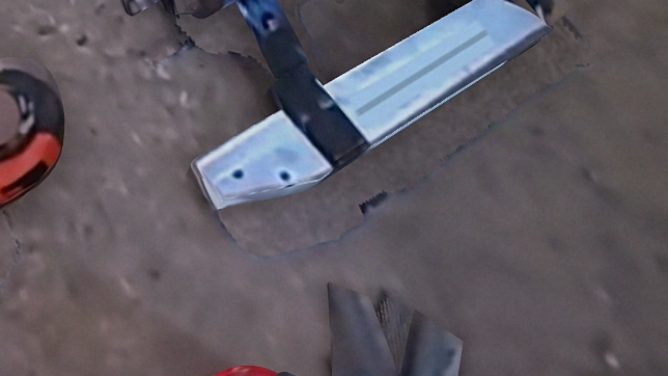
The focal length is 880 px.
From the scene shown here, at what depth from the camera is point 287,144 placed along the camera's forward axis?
22.30 inches

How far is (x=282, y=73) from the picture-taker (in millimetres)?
573

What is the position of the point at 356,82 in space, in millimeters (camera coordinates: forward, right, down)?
(596, 15, -72)

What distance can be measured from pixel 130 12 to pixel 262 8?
3.39 inches

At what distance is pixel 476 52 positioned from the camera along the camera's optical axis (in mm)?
635

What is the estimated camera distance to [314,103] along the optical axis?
0.577 meters

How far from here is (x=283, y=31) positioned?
0.572 m

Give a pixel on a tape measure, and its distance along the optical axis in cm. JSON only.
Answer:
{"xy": [18, 104], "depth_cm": 51.7}

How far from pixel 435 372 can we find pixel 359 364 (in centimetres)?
5.3

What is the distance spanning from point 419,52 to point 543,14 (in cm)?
11.0

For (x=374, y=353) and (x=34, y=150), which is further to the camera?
(x=374, y=353)

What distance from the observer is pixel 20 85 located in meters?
0.522

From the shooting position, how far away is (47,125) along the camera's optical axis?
1.706 ft

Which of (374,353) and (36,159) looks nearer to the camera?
(36,159)

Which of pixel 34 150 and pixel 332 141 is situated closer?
pixel 34 150

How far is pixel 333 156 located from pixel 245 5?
11.7 cm

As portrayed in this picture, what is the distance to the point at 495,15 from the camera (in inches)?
25.62

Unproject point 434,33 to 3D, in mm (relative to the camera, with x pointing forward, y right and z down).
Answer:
(628, 72, -111)
